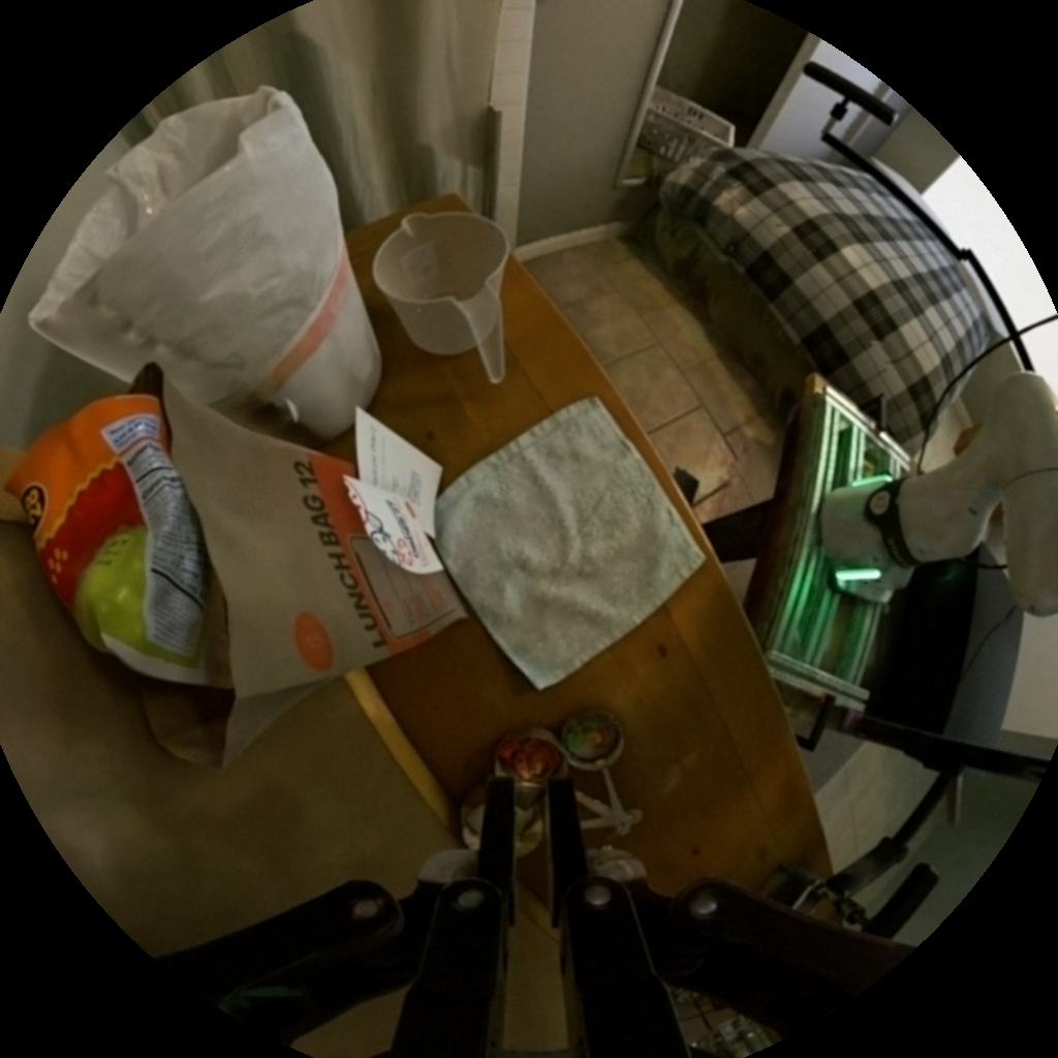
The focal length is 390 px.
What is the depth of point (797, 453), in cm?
57.2
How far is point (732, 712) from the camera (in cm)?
37.8
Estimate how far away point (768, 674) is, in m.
0.387
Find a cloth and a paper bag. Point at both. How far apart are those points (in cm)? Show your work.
Cloth: pixel (561, 514), depth ≈ 38.9 cm
Paper bag: pixel (316, 584), depth ≈ 16.5 cm
Difference in the image plane ≈ 13.8 cm
Depth difference = 38.9 - 16.5 = 22.4 cm
Total distance = √(difference in the image plane² + depth difference²) = √(13.8² + 22.4²) = 26.3 cm
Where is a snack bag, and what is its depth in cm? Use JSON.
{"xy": [98, 461], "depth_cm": 8.4}
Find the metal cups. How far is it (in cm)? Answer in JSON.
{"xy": [586, 755], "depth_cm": 35.6}
